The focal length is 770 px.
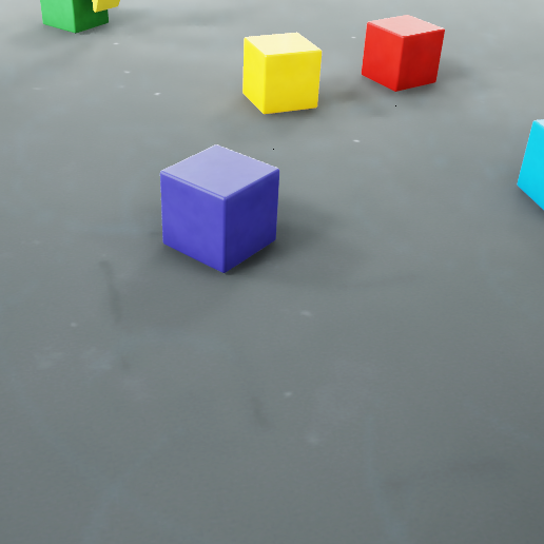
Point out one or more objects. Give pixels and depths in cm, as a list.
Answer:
- red cube (390, 47): 40.6 cm
- blue-violet cube (204, 201): 25.4 cm
- yellow cube (277, 84): 37.4 cm

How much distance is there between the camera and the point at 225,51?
1.503 ft

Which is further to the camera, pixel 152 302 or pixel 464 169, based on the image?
pixel 464 169

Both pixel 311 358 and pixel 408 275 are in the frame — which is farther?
pixel 408 275

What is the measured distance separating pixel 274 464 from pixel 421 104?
258 mm

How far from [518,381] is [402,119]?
0.626ft

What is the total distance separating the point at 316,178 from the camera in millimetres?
326

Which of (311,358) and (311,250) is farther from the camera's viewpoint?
(311,250)

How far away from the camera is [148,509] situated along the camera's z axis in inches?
7.12

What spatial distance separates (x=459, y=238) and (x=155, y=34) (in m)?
0.274

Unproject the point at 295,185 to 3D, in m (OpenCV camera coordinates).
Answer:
(0.010, -0.036, 0.321)

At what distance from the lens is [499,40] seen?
1.627ft

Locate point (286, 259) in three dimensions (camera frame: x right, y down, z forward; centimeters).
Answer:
(0.5, -0.4, 27.3)

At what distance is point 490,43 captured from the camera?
0.490m

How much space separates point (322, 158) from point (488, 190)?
73 millimetres

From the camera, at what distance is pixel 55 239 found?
27.8 cm

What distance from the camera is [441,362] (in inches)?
9.09

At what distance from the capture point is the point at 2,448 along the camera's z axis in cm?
19.4
